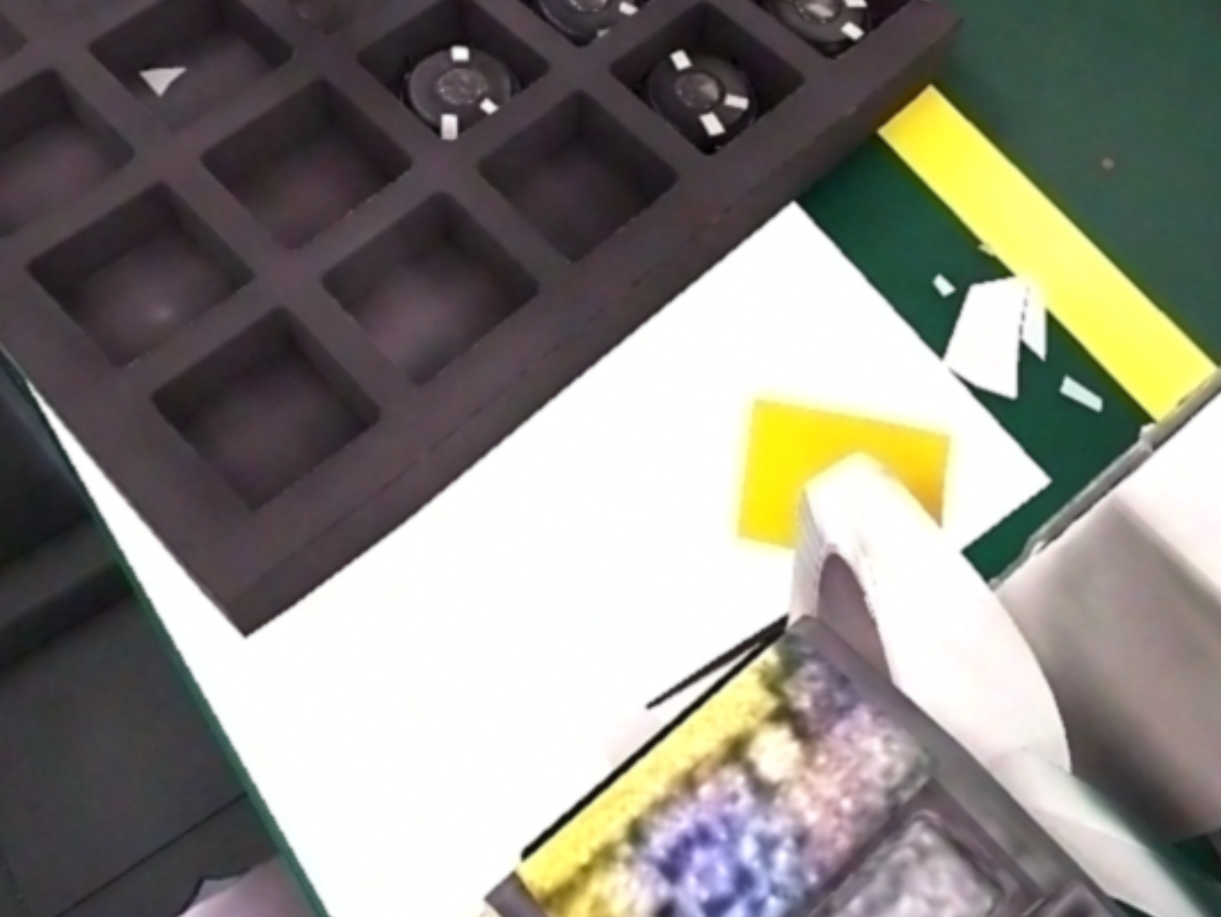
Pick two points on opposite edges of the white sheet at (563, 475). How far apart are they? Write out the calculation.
Actual size ≈ 30.3 cm
Endpoints: (198, 683), (879, 296)
Size in the image = √((879 - 198)² + (683 - 296)²) = 783 px
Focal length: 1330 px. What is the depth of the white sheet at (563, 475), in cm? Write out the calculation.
Depth = focal length × actual size / size in the image = 1330 × 30.3 / 783 = 51.5 cm
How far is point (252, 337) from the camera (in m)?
0.49
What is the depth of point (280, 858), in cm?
80.5
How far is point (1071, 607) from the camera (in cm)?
34.0
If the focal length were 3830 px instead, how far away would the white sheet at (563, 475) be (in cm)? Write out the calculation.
Depth = focal length × actual size / size in the image = 3830 × 30.3 / 783 = 148.2 cm
